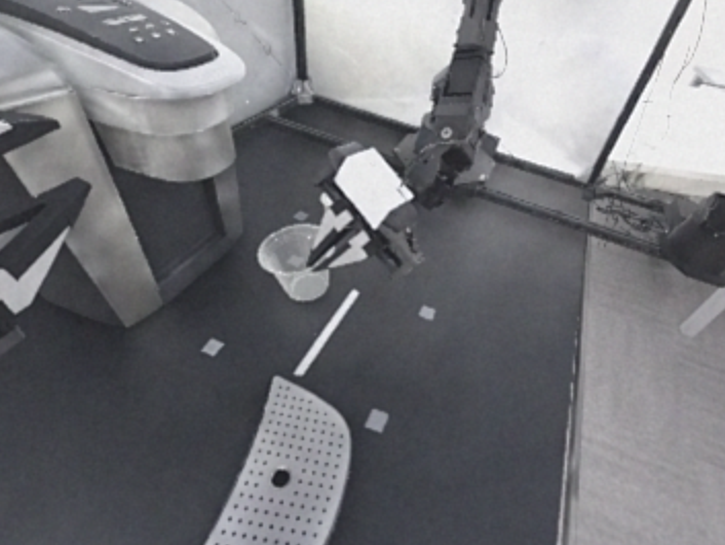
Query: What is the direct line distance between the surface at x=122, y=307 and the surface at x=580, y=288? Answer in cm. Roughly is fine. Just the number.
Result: 64
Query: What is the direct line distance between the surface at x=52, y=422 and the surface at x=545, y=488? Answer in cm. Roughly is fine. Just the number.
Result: 50
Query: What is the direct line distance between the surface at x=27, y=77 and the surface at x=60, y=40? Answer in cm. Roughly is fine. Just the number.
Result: 4
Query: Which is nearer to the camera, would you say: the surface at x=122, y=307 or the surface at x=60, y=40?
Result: surface at x=60, y=40
